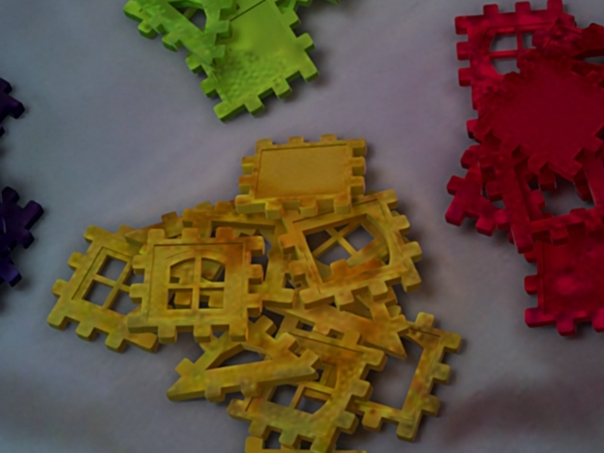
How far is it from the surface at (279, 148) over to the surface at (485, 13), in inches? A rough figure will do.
4 in
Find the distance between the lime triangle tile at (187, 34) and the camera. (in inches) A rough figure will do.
29 in
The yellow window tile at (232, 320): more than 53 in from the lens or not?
no
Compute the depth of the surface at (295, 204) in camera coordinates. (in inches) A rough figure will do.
26 in
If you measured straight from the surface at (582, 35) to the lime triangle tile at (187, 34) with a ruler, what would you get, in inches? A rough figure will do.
7 in
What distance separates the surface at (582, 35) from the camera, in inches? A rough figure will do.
28 in
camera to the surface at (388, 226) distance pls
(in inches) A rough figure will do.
26 in
